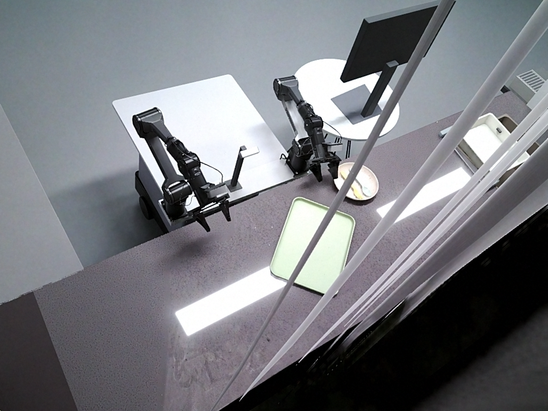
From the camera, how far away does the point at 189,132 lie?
7.262 ft

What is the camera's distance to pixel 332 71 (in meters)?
2.732

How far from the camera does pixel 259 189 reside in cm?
212.3

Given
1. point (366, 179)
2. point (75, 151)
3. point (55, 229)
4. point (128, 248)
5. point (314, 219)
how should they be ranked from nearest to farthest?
point (55, 229)
point (314, 219)
point (366, 179)
point (128, 248)
point (75, 151)

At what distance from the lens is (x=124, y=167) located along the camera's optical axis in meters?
2.898

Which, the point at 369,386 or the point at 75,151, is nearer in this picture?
the point at 369,386

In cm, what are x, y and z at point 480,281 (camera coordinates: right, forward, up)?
(122.9, 295.8, -45.3)

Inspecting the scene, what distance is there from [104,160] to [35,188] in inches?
44.42

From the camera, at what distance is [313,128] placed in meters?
1.982

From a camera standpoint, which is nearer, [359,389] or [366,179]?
[366,179]

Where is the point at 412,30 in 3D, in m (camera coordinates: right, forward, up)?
(0.616, 2.207, 0.777)

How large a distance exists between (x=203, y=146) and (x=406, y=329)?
1469 millimetres

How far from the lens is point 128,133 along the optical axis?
7.012 feet

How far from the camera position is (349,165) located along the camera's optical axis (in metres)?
2.144

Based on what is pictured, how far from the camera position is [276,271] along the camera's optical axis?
5.913 ft

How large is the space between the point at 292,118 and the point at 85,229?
1285mm

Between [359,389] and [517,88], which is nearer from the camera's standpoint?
[359,389]

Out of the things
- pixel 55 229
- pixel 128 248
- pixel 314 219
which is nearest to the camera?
pixel 55 229

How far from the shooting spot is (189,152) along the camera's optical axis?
1.677 meters

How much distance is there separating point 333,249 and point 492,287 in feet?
5.018

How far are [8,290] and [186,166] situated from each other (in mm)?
680

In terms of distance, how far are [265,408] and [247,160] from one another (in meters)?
1.141

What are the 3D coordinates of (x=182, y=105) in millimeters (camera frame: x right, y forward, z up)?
(-421, 2295, 460)
